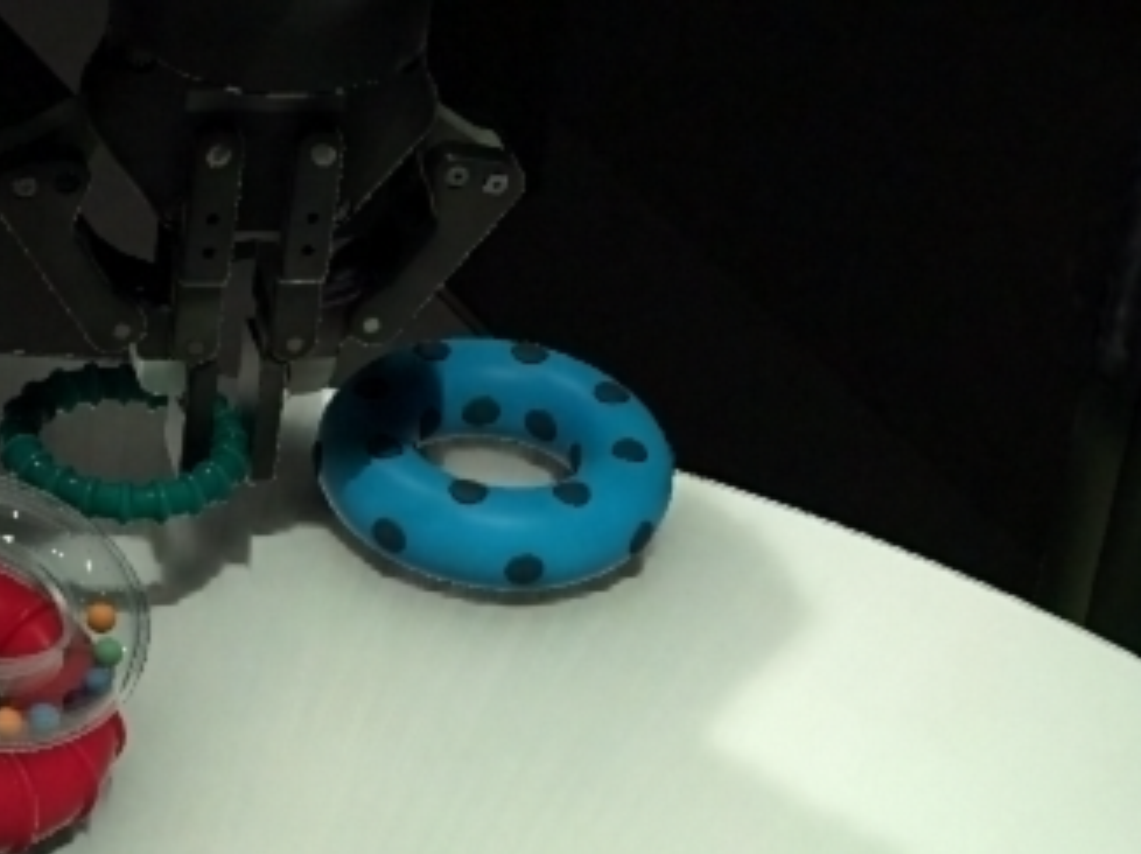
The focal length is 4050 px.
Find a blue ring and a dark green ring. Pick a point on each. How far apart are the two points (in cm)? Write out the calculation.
Blue ring: at (498, 554), depth ~ 105.6 cm
Dark green ring: at (15, 439), depth ~ 100.8 cm
Gap across the image ~ 11.9 cm
Depth gap = 105.6 - 100.8 = 4.8 cm
Total distance = sqrt(gap across the image**2 + depth gap**2) = sqrt(11.9**2 + 4.8**2) = 12.8 cm
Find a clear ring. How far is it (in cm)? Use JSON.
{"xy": [78, 575], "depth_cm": 96.4}
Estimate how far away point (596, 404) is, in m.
1.105
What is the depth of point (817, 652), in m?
1.077
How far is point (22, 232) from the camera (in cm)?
96.2
